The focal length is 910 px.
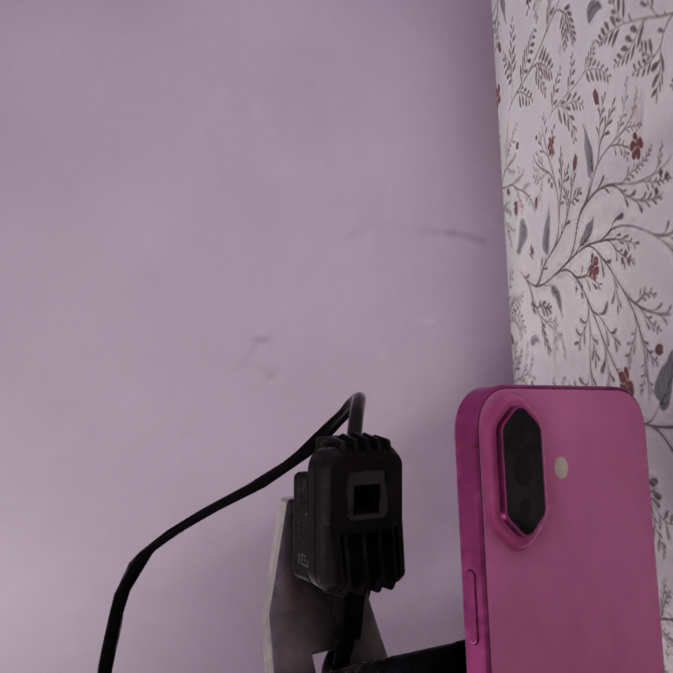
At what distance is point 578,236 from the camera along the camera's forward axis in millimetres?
553

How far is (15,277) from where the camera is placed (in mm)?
772

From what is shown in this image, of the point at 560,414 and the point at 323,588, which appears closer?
the point at 560,414

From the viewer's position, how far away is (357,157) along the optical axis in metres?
0.79

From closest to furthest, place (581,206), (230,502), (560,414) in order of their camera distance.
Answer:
(560,414), (230,502), (581,206)

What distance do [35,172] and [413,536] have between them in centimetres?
45.4

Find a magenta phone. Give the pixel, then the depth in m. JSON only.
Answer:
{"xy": [544, 521], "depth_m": 0.238}

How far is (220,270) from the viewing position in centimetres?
78.3

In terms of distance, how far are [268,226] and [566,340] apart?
302 mm

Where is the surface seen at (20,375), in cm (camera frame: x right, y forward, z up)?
(-27.1, 77.4, -3.3)

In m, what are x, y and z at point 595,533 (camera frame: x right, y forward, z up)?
(0.071, 0.252, -0.054)

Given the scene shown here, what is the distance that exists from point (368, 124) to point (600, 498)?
58.4 cm

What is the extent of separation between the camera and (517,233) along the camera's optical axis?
0.69 metres

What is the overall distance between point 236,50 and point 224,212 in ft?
0.46

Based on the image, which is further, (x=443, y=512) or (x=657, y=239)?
(x=443, y=512)

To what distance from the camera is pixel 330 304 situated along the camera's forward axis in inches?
31.10

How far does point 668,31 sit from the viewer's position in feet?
1.36

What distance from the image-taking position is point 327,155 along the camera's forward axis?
0.79 m
